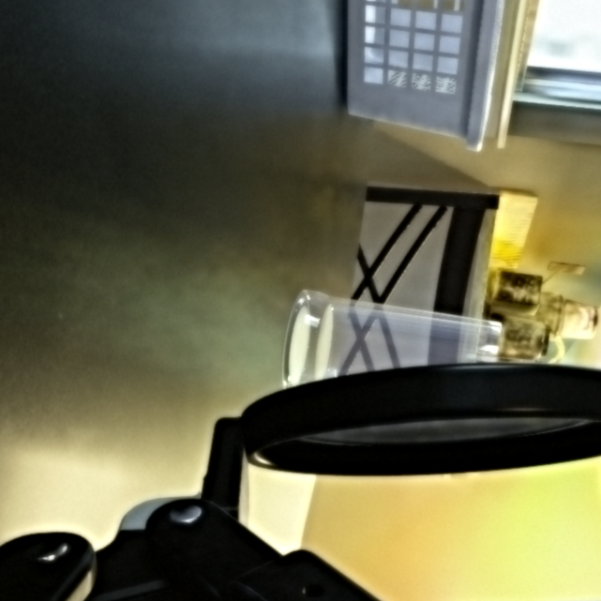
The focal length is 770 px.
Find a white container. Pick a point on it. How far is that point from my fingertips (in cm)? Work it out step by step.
Where the fingertips would meet: at (424, 429), depth: about 17.3 cm
White container: at (428, 78), depth: about 70.4 cm
Ahead = object depth - fingertip depth = 70.4 - 17.3 = 53.1 cm
Right of the fingertips: about 5.8 cm
Down from the fingertips: about -26.3 cm
Distance = sqrt(ahead^2 + right^2 + down^2) = sqrt(53.1^2 + 5.8^2 + (-26.3)^2) = 59.5 cm
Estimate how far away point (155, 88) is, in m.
0.29
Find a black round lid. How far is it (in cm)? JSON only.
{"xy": [573, 404], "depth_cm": 12.1}
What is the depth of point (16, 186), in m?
0.22
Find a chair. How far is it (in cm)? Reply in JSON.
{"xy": [463, 232], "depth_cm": 128.2}
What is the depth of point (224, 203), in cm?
39.2
